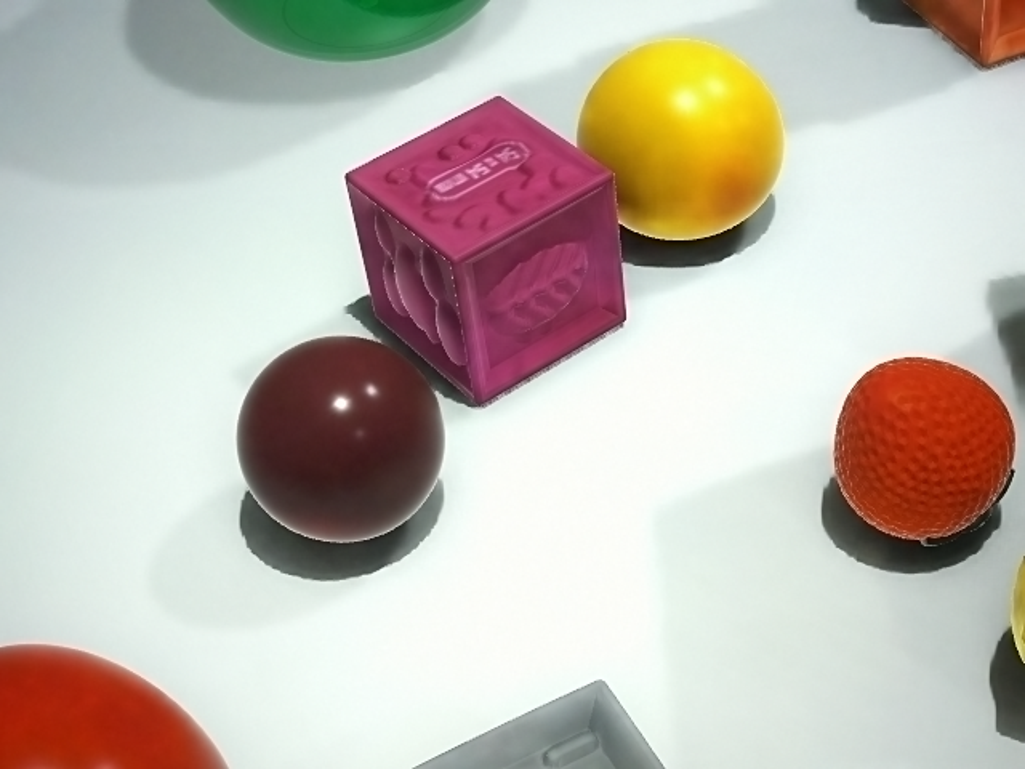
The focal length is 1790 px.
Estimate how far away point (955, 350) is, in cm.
49.5
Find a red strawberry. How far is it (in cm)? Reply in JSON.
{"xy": [956, 438], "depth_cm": 41.6}
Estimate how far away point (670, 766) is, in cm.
40.5
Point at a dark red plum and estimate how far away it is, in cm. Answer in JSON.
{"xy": [349, 468], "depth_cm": 43.3}
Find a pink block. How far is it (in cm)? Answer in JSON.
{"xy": [510, 242], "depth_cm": 47.6}
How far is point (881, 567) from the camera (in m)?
0.441
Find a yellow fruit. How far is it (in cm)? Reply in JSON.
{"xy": [700, 161], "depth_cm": 50.8}
